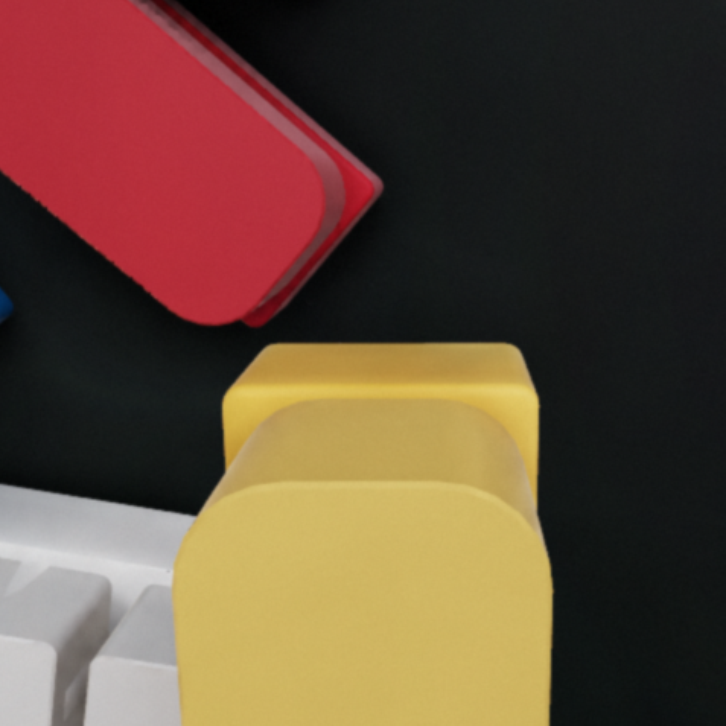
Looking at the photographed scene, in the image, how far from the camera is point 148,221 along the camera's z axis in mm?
115

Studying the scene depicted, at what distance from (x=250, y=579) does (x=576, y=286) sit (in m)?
0.102

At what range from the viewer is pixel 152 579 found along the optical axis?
5.73 inches

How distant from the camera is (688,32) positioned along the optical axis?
136 millimetres

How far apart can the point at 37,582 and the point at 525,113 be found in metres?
0.114

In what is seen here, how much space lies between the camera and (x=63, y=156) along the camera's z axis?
11.4 cm

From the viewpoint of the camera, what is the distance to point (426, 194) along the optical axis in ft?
0.486

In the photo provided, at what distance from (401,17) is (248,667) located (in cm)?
11.3

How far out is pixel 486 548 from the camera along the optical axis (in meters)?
0.062

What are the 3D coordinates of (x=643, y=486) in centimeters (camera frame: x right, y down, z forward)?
(5.5, 2.4, 15.7)

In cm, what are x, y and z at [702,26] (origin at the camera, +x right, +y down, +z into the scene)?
(5.9, -5.9, 13.5)

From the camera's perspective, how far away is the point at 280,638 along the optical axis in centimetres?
6.6

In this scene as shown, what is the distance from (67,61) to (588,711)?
0.498 ft

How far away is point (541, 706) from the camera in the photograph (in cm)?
6.5

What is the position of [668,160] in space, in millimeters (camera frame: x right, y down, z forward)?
(55, -37, 142)

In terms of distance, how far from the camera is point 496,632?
64 mm

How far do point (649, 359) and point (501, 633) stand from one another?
99mm
